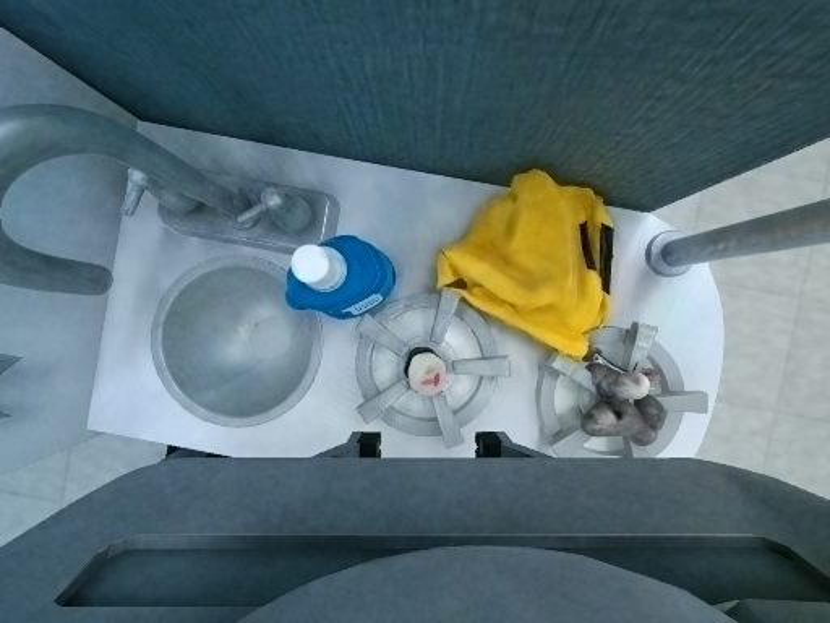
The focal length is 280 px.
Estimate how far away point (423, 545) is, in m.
0.063
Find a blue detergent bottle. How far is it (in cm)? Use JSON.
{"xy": [365, 276], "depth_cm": 17.3}
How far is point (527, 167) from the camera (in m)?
0.225
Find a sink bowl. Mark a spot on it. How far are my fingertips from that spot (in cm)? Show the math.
Where the fingertips would meet: at (428, 445), depth ≈ 14.9 cm
Sink bowl: at (268, 365), depth ≈ 32.0 cm
Ahead = object depth − fingertip depth = 32.0 − 14.9 = 17.1 cm
Right of the fingertips ≈ -17.2 cm
Down from the fingertips ≈ -0.9 cm
Distance = √(ahead² + right² + down²) = √(17.1² + (-17.2)² + (-0.9)²) = 24.3 cm
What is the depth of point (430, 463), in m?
0.093
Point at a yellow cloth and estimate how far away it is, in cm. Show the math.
Pixel: (551, 266)
Opposite edges: (503, 322), (576, 186)
Size in the image = √((576 − 503)² + (322 − 186)²) = 154 px
Physical size ≈ 12.4 cm
Distance from the camera = focal length × physical size / size in the image = 280 × 12.4 / 154 = 22.5 cm
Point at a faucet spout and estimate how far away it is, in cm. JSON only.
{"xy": [114, 140], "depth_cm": 13.5}
